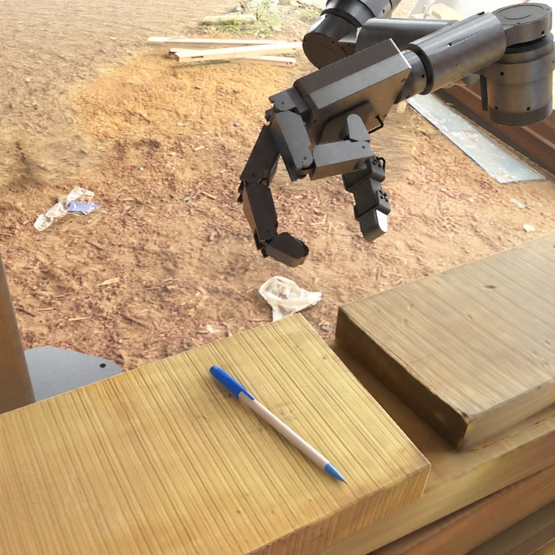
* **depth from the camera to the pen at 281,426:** 502 millimetres.
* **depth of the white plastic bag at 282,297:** 2118 millimetres.
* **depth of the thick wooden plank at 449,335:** 604 millimetres.
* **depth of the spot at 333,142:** 546 millimetres.
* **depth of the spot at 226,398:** 531 millimetres.
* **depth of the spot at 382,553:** 554 millimetres.
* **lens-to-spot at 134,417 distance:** 511 millimetres.
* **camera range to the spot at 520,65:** 652 millimetres.
